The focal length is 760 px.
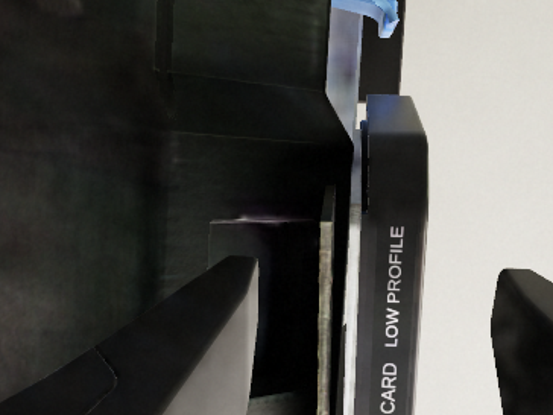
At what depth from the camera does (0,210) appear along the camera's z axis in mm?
111

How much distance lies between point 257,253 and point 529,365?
5.5 centimetres

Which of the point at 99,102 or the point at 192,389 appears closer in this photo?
the point at 192,389

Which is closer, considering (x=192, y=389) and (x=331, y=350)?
(x=192, y=389)

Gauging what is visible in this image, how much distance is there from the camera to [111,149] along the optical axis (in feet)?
0.363

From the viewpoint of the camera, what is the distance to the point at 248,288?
92 mm

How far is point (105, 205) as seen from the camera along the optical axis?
4.38 inches

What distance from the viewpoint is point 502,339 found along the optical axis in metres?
0.099

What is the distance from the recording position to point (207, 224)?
0.381 ft

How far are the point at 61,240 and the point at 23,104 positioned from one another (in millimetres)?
20

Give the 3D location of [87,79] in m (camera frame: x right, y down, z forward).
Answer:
(-0.027, -0.018, 0.112)

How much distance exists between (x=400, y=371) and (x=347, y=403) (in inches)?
0.41

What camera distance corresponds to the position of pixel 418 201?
0.110 meters

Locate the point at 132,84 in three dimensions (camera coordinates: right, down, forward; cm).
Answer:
(-2.1, -1.8, 11.2)

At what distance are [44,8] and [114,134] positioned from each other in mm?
21

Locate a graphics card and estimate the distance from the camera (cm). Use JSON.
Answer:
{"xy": [369, 414], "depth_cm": 12.1}

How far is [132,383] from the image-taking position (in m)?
0.066
